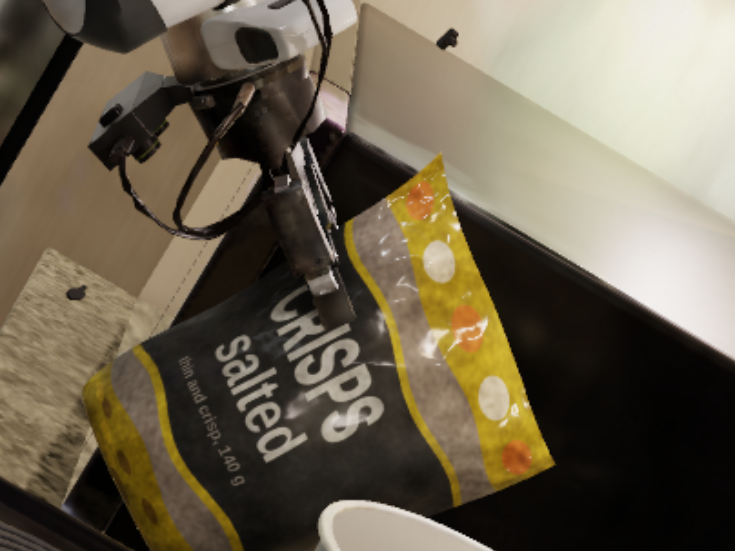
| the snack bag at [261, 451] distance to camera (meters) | 1.91 |
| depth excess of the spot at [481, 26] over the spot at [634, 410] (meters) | 0.62 |
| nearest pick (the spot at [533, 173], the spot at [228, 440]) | spot at [228, 440] |
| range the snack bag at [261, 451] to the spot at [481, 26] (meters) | 0.83 |
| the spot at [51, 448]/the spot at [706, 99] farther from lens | spot at [706, 99] |
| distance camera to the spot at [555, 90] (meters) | 2.67 |
